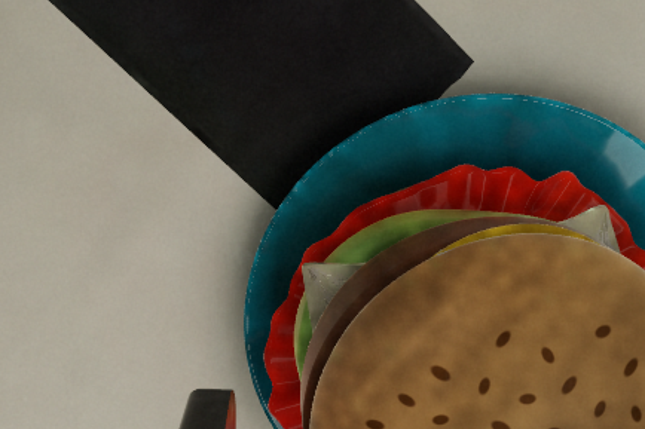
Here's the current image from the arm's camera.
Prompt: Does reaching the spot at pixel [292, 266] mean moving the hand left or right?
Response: left

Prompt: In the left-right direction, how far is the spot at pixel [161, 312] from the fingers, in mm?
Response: 63 to the left

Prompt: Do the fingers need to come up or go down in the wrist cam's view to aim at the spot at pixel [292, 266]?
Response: up

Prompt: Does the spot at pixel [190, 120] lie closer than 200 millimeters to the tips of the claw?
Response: Yep

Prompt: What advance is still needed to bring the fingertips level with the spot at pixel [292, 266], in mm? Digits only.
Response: 42

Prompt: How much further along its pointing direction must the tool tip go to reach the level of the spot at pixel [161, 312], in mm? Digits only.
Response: 49

